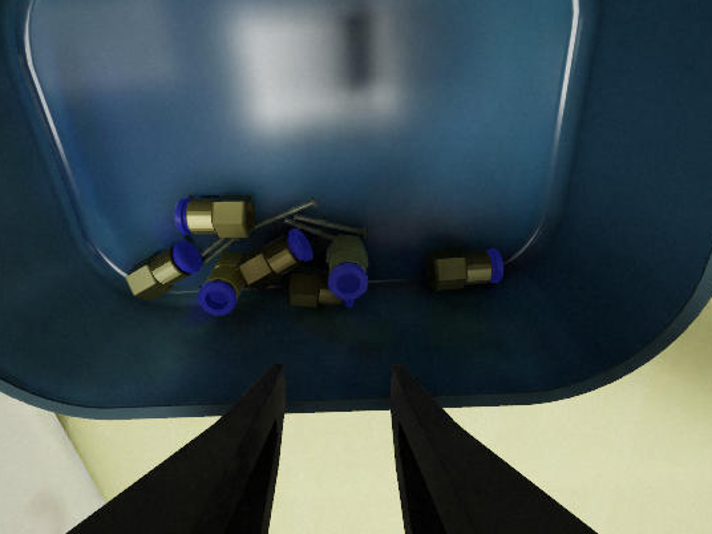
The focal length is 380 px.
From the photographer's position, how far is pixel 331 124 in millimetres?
149

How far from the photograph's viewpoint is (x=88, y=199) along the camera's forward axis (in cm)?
15.9

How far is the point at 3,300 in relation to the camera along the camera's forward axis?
13.4cm

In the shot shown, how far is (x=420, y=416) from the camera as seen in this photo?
0.263 feet

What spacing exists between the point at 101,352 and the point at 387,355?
0.375 feet

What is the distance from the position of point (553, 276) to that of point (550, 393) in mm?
51

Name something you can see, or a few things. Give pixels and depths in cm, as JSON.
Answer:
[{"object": "pipe connector", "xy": [342, 266], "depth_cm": 14.3}]

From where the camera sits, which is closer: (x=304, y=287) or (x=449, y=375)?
(x=449, y=375)

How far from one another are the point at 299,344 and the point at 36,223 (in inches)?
4.56

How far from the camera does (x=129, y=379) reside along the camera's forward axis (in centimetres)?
14.4

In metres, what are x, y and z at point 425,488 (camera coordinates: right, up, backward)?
(0.016, -0.051, -0.094)

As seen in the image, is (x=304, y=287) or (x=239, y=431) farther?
(x=304, y=287)

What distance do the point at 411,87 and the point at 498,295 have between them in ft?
0.321

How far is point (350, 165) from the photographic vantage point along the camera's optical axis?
15.7 cm

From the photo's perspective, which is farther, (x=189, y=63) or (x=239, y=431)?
(x=189, y=63)

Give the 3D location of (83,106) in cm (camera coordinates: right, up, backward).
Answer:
(-10.9, 6.4, -14.1)

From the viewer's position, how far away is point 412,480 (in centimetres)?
9.5

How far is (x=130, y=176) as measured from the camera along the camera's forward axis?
0.508 feet
